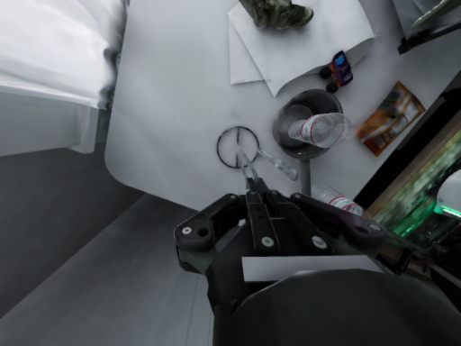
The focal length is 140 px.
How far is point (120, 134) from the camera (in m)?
0.395
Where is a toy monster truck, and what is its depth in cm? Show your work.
Position in the image: (339, 58)
Opposite edges: (330, 64), (344, 85)
Apparent size = √((344 - 330)² + (85 - 64)²) = 25 px
Actual size ≈ 6.0 cm
Depth = focal length × actual size / apparent size = 140 × 6.0 / 25 = 33.6 cm
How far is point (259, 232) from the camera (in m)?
0.074
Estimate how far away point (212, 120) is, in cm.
38.9
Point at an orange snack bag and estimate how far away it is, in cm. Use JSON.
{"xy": [400, 104], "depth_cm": 35.8}
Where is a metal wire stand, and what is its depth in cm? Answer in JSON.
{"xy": [295, 177], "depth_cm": 19.5}
